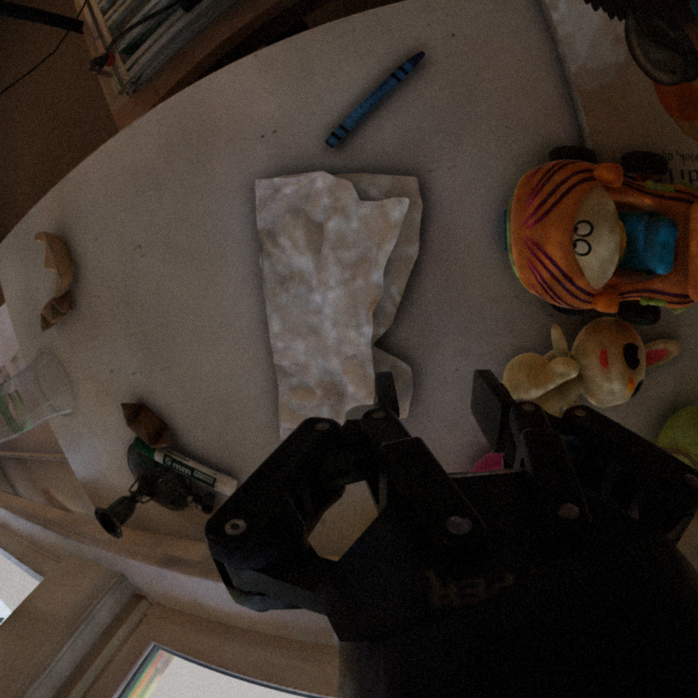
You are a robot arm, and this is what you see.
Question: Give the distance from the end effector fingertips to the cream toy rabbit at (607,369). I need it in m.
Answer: Around 0.106m to the cream toy rabbit at (607,369).

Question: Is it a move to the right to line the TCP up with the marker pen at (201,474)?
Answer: No

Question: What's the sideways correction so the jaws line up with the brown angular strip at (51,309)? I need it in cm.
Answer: 35.6cm to the left, more or less.

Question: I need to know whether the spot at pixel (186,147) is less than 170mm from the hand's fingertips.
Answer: No

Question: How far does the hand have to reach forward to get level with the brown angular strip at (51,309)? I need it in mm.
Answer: I'd say 155mm.

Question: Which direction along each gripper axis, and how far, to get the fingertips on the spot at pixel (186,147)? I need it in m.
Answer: Move 0.162m to the left, 0.140m up and 0.128m forward.

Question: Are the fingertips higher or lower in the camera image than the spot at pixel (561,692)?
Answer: In the camera image, the fingertips appear higher than the spot at pixel (561,692).

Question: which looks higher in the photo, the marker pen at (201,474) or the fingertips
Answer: The fingertips are higher in the photo.

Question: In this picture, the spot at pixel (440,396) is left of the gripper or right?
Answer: Right, no doubt.

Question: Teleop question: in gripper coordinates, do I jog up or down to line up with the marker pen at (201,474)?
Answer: Go down.

